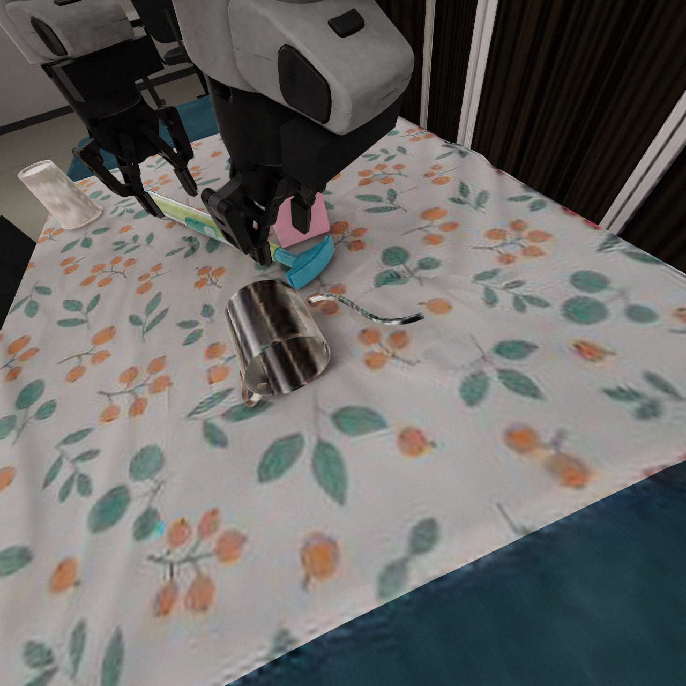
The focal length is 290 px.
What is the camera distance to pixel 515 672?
15.1cm

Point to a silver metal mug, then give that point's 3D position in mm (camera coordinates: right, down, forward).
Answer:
[277, 333], at (-48, -7, 210)

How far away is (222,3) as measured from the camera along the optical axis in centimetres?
12.6

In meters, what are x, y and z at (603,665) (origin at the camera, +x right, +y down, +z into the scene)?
(0.135, 0.167, 0.148)

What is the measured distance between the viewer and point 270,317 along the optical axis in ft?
0.721

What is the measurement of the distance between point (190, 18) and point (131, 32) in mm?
228

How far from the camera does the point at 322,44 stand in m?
0.130

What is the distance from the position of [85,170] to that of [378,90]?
2.897 feet

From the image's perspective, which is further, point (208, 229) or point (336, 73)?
point (208, 229)

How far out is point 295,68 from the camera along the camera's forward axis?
5.35 inches

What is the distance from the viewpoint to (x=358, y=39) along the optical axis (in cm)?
13.8

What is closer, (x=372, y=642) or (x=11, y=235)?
(x=372, y=642)

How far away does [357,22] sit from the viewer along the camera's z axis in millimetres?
138

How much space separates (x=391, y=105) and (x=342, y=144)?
0.052 meters

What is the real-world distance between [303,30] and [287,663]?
0.329 meters

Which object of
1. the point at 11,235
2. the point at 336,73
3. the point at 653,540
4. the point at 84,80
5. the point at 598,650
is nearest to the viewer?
the point at 336,73

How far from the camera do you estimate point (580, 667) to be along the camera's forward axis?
149 millimetres

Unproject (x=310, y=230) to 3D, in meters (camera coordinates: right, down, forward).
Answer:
(-0.043, -0.149, 0.380)

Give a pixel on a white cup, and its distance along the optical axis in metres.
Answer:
(70, 216), 0.504 metres
